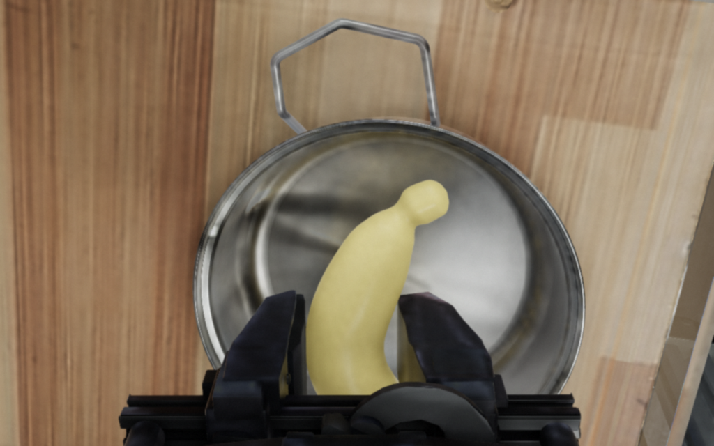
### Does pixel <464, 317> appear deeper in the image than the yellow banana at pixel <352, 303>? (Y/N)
Y.

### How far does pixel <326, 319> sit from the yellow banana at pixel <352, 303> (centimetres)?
About 0.9 cm.

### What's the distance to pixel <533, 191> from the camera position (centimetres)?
About 20.0 cm.

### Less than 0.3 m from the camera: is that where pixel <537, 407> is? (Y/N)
Y.

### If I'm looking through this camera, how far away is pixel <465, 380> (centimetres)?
About 17.4 cm.

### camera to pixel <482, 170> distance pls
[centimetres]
About 22.9 cm.

